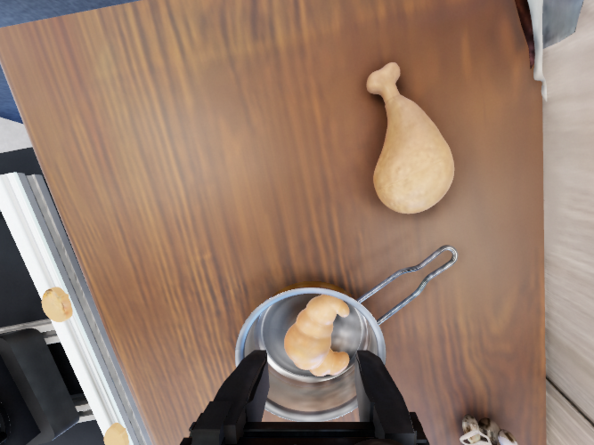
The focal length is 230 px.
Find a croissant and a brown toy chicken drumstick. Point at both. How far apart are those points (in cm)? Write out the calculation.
Croissant: pixel (307, 338), depth ~ 15.0 cm
Brown toy chicken drumstick: pixel (409, 160), depth ~ 12.2 cm
Offset across the image ~ 12.3 cm
Depth offset = 15.0 - 12.2 = 2.8 cm
Straight-line distance = sqrt(offset across the image**2 + depth offset**2) = sqrt(12.3**2 + 2.8**2) = 12.6 cm
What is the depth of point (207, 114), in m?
0.149
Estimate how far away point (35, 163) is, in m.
0.205
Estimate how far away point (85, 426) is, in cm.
25.4
